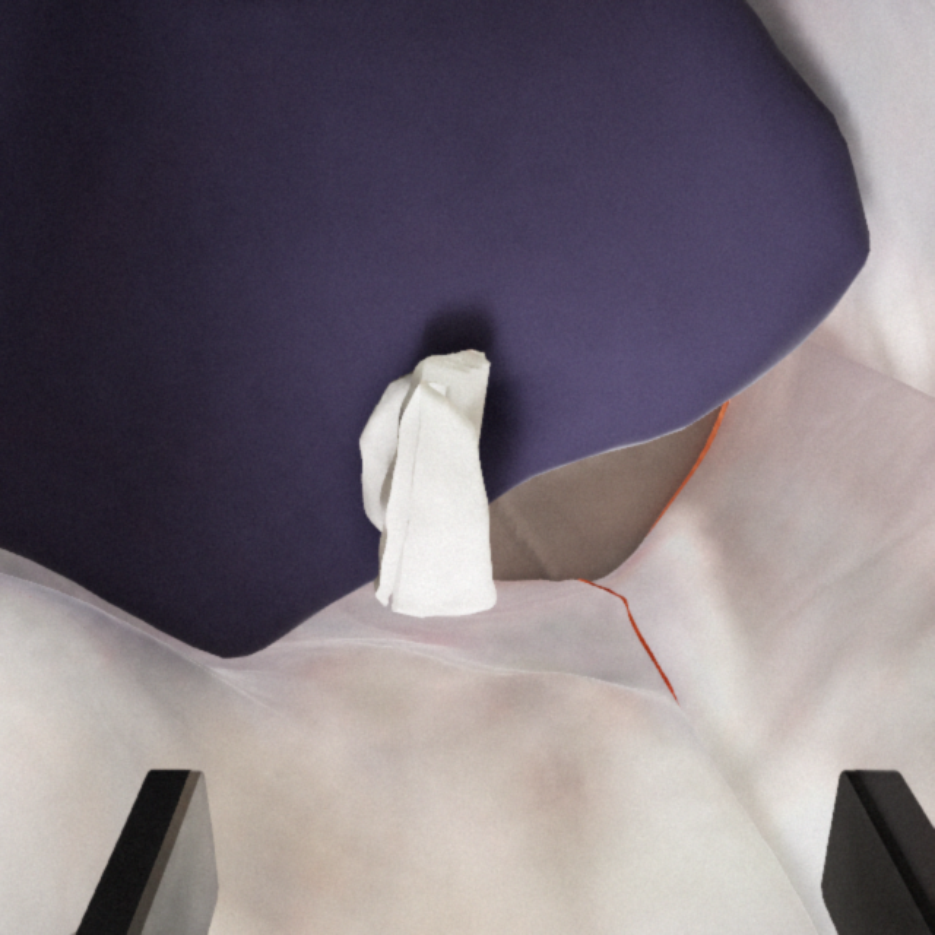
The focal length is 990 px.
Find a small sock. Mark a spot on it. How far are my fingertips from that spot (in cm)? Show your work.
Where the fingertips would meet: at (515, 772), depth ≈ 13.9 cm
Small sock: at (436, 552), depth ≈ 30.4 cm
Forward = object depth - fingertip depth = 30.4 - 13.9 = 16.5 cm
Right of the fingertips ≈ -1.6 cm
Down from the fingertips ≈ -1.7 cm
Distance = √(forward² + right² + down²) = √(16.5² + (-1.6)² + (-1.7)²) = 16.7 cm
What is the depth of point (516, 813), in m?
0.382
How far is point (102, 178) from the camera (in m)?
0.270
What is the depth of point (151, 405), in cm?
28.2
